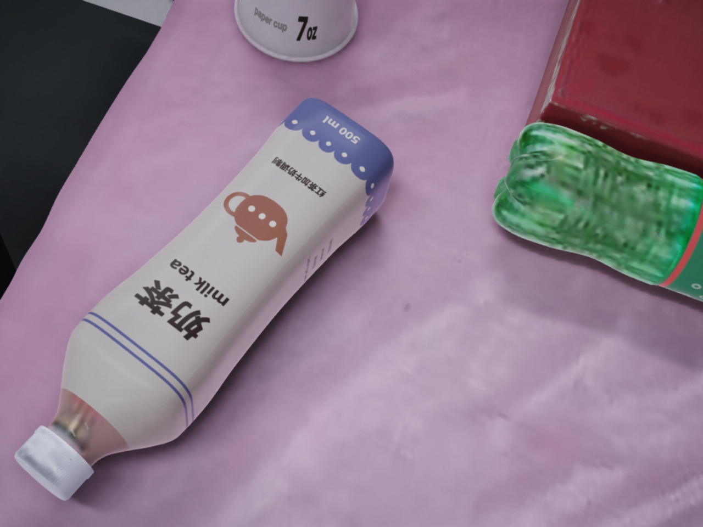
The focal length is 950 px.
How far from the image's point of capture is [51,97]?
3.920ft

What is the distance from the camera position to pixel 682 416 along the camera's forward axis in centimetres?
49.2

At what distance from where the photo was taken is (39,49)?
122.5 cm

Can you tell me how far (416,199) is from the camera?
1.745 feet

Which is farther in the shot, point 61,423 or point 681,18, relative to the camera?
point 681,18

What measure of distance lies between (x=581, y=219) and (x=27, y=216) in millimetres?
808

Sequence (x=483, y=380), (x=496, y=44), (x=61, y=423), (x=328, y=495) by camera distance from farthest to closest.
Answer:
(x=496, y=44), (x=483, y=380), (x=328, y=495), (x=61, y=423)

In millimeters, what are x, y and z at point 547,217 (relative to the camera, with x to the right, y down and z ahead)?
(100, -24, 484)

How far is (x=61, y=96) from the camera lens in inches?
47.13

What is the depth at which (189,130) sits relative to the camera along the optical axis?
21.02 inches

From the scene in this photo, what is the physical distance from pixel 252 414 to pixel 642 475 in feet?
0.65

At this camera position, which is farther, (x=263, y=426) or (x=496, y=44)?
(x=496, y=44)

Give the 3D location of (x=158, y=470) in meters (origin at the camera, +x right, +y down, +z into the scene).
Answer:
(-0.091, 0.097, 0.447)

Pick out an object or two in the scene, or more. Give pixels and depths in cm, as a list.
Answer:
- milk tea bottle (144, 332): 41.2 cm
- green soda bottle (618, 190): 47.9 cm

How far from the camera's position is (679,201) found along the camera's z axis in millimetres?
477

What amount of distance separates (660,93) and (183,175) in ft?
0.87

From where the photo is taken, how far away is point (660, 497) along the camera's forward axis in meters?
0.47

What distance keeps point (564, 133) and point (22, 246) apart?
783 millimetres
